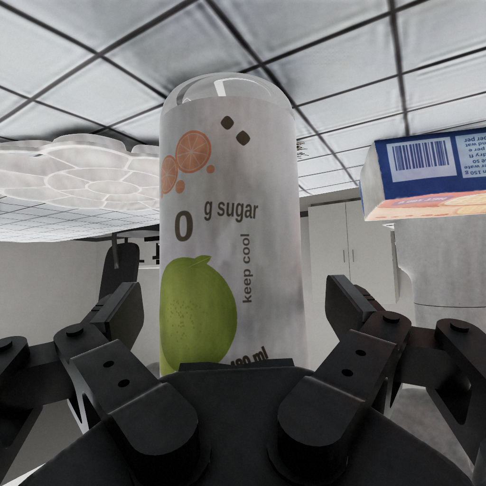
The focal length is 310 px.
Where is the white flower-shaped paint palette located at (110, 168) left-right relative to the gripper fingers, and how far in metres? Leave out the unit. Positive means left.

0.080

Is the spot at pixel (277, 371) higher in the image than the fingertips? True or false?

False.

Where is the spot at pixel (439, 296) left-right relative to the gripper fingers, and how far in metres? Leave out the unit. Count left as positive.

-0.299

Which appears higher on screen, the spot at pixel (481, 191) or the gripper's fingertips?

The spot at pixel (481, 191).

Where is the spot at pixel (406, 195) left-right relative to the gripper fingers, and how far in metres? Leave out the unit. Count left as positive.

-0.108

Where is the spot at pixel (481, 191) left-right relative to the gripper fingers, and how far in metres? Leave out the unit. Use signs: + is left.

-0.149

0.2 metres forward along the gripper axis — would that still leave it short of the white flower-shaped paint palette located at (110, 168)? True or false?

False.

